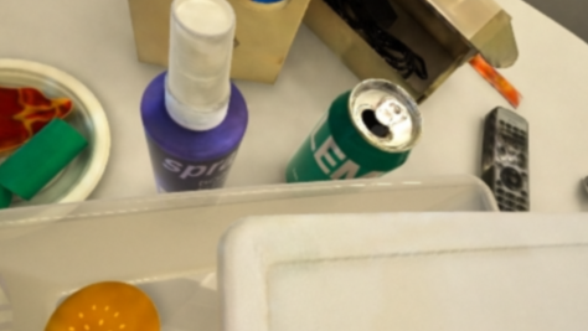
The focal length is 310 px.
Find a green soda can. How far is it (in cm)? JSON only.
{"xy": [351, 145], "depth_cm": 19.9}
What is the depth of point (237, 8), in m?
0.249
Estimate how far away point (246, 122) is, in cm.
15.3
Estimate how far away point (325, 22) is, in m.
0.357
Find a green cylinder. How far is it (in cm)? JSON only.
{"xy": [57, 145], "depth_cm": 23.0}
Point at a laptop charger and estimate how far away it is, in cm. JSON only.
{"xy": [365, 0], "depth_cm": 36.1}
